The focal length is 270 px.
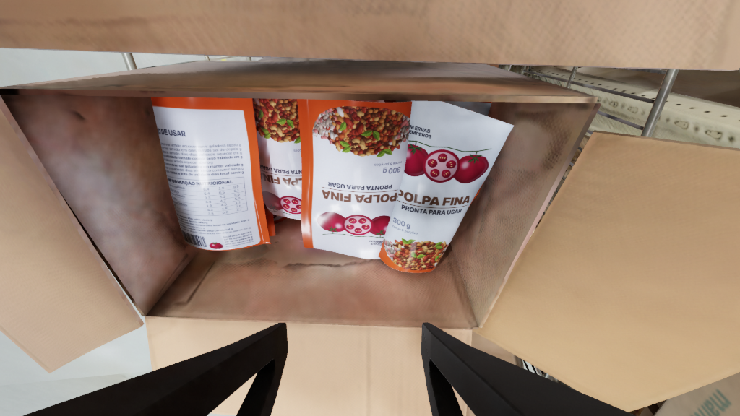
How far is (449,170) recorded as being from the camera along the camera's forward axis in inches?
9.27

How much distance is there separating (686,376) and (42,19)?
1.092 ft

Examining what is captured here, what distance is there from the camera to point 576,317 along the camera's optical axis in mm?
179

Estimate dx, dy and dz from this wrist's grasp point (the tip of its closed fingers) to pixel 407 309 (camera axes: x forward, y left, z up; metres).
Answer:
(0.141, -0.042, -0.041)

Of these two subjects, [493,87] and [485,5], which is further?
[493,87]

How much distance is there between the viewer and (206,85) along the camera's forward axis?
0.152m

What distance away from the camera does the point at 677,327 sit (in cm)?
14.3

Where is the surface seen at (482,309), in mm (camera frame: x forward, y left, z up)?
(235, -96, -87)

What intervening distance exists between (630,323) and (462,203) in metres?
0.136

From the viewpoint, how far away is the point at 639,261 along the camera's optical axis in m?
0.144

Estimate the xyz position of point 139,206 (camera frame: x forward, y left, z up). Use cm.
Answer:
(23.4, 19.7, 0.1)

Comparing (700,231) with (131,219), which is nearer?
(700,231)

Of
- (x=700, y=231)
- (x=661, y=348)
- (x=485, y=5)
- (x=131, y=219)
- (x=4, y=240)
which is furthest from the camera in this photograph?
(x=131, y=219)

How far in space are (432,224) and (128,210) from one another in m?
0.258

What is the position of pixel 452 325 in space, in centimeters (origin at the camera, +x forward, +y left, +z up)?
(24.0, -7.2, -10.3)

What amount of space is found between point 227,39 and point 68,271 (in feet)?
0.704

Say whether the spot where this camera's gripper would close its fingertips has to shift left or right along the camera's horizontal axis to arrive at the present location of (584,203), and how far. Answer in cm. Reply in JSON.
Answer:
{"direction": "right", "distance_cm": 12.6}

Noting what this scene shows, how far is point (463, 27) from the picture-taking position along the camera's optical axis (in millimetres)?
92

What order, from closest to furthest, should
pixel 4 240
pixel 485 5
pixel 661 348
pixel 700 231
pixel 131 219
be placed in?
pixel 485 5 → pixel 700 231 → pixel 661 348 → pixel 4 240 → pixel 131 219

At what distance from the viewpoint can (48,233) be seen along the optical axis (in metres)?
0.174

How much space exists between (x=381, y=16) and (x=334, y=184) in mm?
160

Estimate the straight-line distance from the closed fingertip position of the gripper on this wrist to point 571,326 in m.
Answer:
0.161

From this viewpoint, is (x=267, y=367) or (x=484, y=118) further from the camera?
(x=484, y=118)

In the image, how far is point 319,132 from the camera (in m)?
0.219

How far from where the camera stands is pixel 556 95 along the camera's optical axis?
135mm

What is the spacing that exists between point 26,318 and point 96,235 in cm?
9.7

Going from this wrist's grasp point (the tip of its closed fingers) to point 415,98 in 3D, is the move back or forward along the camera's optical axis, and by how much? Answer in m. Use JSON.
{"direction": "forward", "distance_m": 0.022}
